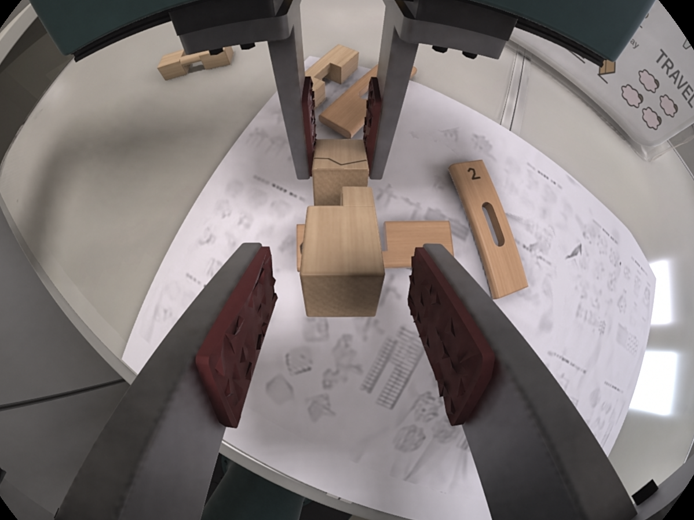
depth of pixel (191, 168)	17.8 cm.
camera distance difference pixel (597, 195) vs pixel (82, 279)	3.2 cm.
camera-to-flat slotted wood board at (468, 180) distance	17.2 cm.
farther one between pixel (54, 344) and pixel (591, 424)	Pixel (54, 344).
